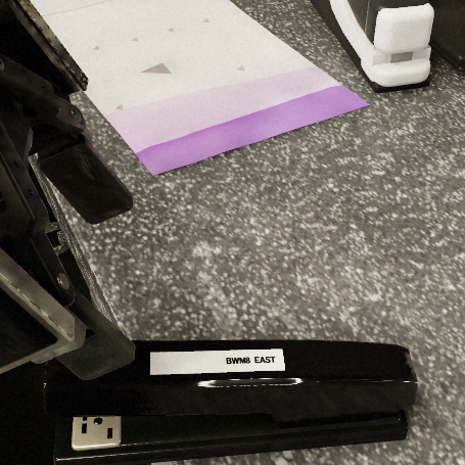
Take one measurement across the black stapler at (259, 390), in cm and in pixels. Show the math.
Physical size ≈ 16.4 cm
Edges: (45, 410), (415, 377)
Size in pixels = √((415 - 45)² + (410 - 377)²) = 371 px
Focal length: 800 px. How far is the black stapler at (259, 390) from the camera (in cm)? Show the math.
Depth = focal length × physical size / size in pixels = 800 × 16.4 / 371 = 35.4 cm
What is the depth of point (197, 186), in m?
0.513
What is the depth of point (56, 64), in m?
0.307
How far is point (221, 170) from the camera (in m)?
0.526
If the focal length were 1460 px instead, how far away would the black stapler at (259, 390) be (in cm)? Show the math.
Depth = focal length × physical size / size in pixels = 1460 × 16.4 / 371 = 64.5 cm
